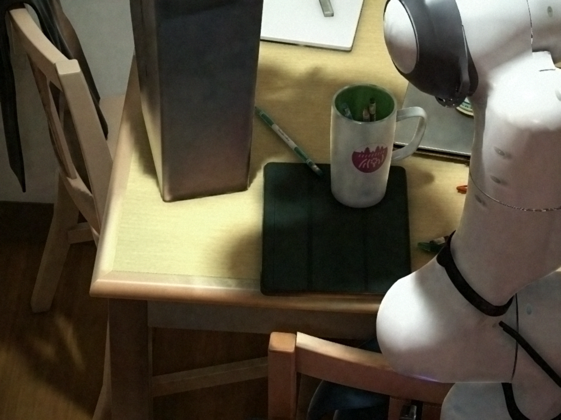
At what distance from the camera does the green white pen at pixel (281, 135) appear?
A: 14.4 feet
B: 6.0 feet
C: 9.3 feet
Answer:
C
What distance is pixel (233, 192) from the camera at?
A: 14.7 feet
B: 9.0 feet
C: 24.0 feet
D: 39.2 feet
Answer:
B
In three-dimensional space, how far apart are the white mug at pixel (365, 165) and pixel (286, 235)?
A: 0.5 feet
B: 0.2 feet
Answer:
A
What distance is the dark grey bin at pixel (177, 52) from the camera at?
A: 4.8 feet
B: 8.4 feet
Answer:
B
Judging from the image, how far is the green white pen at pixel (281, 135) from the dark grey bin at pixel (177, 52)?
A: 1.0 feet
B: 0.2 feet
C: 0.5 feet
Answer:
A
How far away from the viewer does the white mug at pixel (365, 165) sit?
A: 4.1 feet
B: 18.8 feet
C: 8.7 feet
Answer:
C
